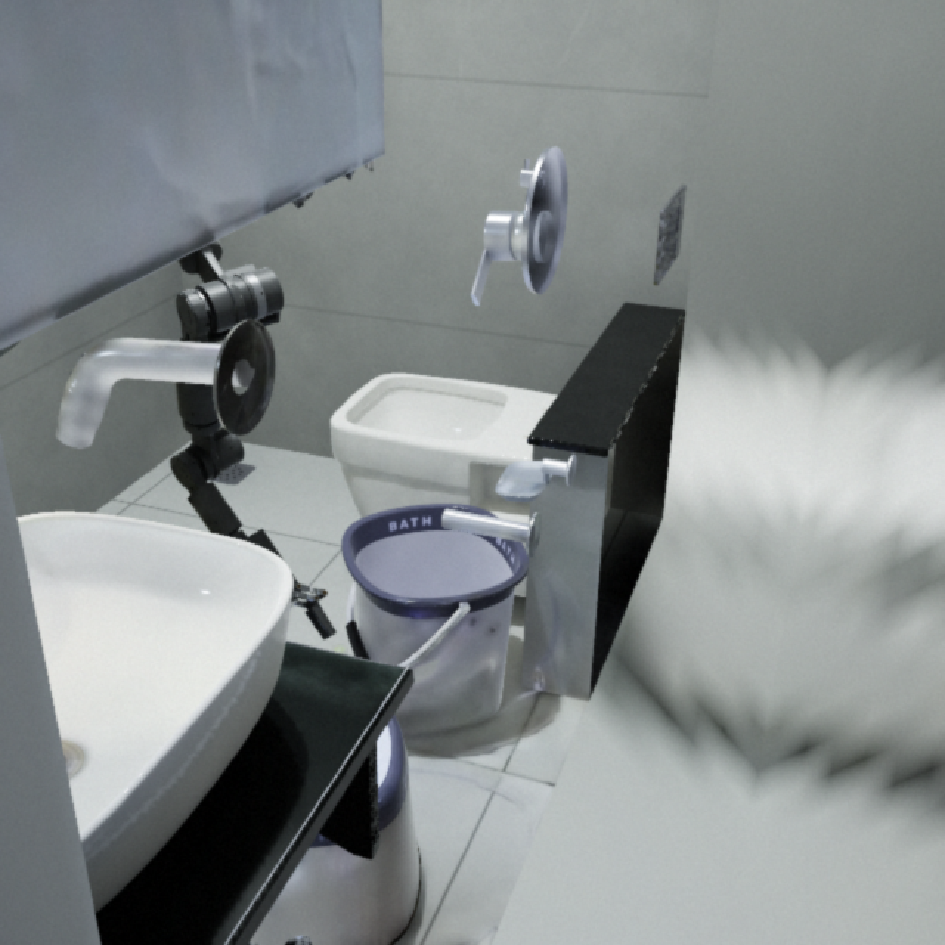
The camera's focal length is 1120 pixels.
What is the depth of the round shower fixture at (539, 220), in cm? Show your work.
Physical size ~ 17.0 cm
Opposite edges: (529, 290), (551, 146)
Size in the image = sqrt((551 - 529)**2 + (290 - 146)**2) = 146 px
Depth = focal length * physical size / size in the image = 1120 * 17.0 / 146 = 130.4 cm
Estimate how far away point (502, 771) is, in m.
2.018
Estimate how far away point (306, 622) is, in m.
2.419
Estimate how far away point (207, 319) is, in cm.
153.1
